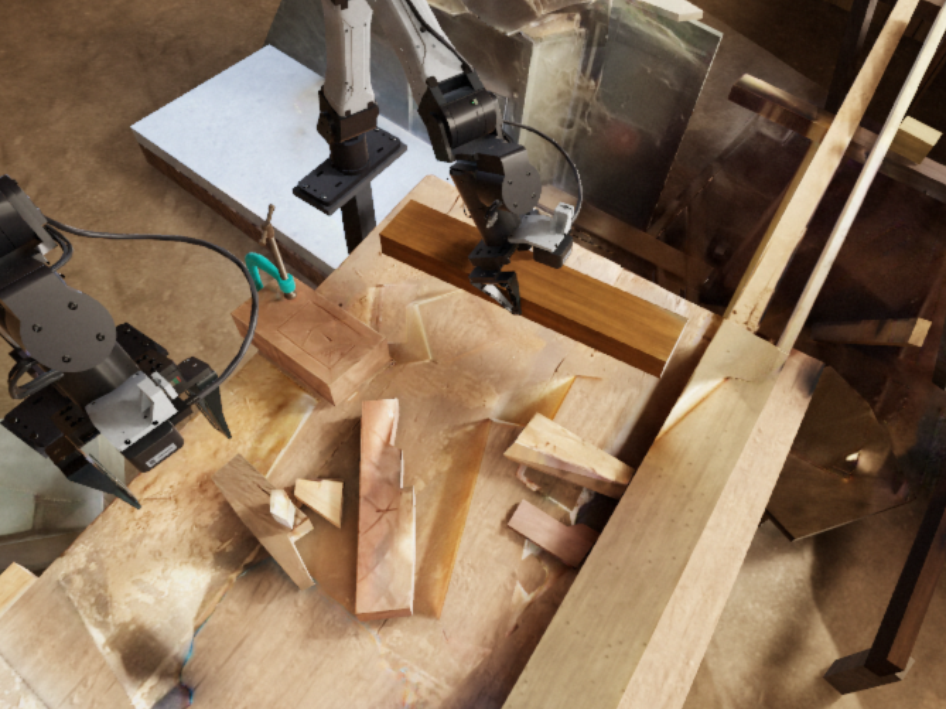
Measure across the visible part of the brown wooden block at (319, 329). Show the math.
Real size ≈ 12.0 cm
Edges: (288, 372), (338, 305)
Apparent size = √((338 − 288)² + (372 − 305)²) = 84 px
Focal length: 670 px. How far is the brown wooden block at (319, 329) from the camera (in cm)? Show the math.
Depth = focal length × real size / apparent size = 670 × 12.0 / 84 = 95.7 cm
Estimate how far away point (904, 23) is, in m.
1.536
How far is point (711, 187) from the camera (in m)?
2.489
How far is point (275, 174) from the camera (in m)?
2.113
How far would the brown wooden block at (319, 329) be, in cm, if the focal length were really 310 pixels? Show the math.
Depth = focal length × real size / apparent size = 310 × 12.0 / 84 = 44.3 cm
